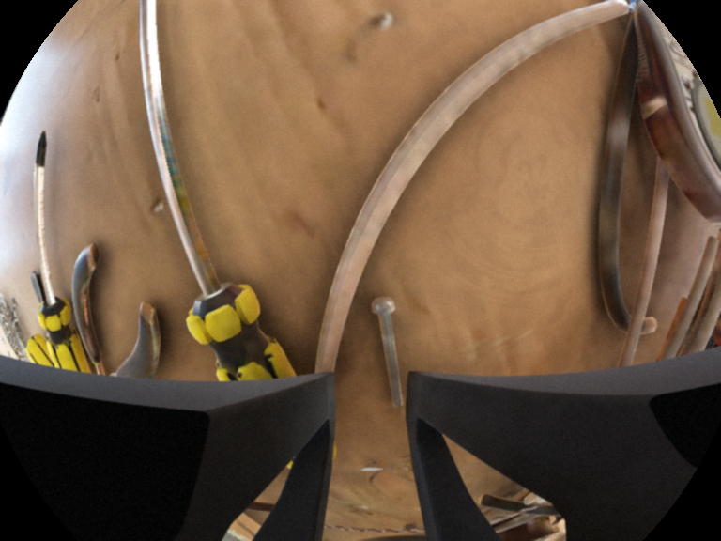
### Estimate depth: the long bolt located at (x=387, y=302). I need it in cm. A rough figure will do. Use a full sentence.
From the lens, the long bolt located at (x=387, y=302) is about 6 centimetres away.

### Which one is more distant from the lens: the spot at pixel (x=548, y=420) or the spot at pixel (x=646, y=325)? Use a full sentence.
Seen from the camera, of the spot at pixel (x=548, y=420) and the spot at pixel (x=646, y=325) the further one is the spot at pixel (x=646, y=325).

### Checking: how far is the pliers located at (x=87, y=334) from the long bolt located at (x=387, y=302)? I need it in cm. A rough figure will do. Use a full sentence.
As the crow flies, the pliers located at (x=87, y=334) to the long bolt located at (x=387, y=302) is 12 centimetres.

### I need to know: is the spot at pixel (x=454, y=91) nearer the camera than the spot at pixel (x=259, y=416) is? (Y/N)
N

